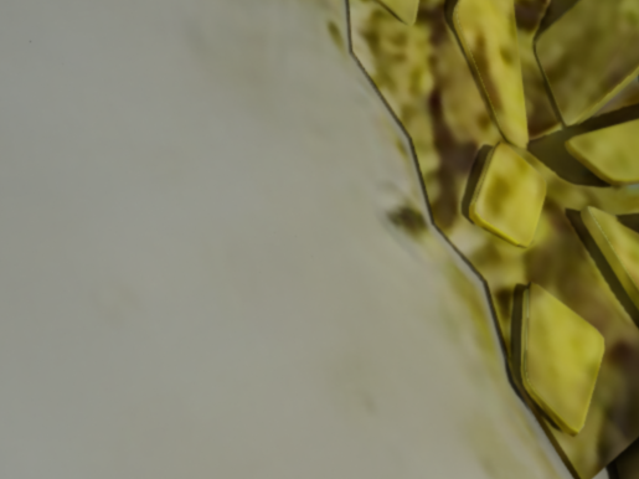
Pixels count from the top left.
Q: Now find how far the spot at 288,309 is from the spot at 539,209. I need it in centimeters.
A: ~8.7 cm.
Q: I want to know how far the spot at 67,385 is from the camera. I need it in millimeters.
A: ~219 mm.
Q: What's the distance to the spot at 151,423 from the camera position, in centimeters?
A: ~22.4 cm.
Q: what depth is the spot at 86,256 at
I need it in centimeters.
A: ~23.7 cm.
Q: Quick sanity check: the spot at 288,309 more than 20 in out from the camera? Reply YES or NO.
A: NO.
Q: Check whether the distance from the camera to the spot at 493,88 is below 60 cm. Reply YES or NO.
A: YES.
